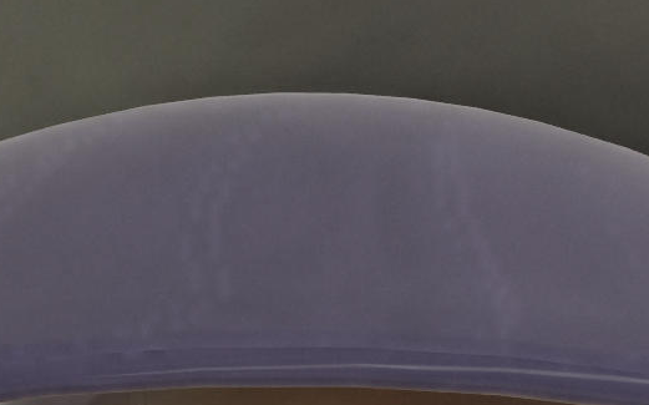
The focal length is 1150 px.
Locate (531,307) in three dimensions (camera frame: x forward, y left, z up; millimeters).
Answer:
(42, -7, -4)

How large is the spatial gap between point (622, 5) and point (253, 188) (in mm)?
80

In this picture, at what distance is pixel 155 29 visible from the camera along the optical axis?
0.407ft

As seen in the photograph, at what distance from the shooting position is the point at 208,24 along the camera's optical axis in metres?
0.12

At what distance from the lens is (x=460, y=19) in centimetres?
12.2

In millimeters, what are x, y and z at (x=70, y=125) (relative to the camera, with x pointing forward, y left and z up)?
(69, 15, 5)

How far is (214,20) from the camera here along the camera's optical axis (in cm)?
12.4

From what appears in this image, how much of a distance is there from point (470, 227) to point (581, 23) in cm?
7.9

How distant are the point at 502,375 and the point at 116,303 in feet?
0.04

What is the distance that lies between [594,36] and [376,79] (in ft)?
0.08

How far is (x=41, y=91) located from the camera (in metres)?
0.13

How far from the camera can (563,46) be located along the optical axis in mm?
122

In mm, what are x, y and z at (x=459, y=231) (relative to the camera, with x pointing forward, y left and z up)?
(48, -6, -1)

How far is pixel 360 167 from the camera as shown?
5.5cm

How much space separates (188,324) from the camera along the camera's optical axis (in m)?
0.04

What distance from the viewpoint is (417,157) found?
0.06 meters
